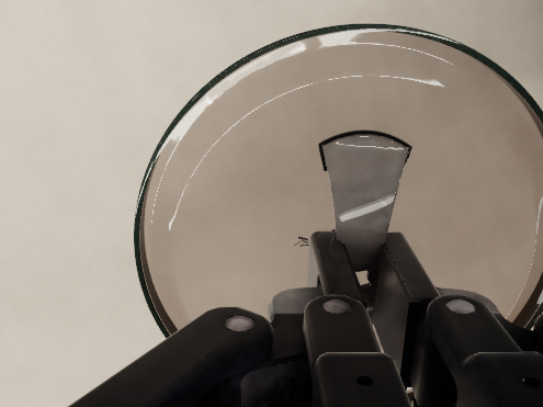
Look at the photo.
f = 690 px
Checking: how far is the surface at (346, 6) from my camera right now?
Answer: 25.5 centimetres.
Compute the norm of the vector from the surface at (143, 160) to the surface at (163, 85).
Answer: 3.0 centimetres.
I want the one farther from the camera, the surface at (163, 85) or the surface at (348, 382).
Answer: The surface at (163, 85).
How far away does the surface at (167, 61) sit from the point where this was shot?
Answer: 25.7 centimetres.
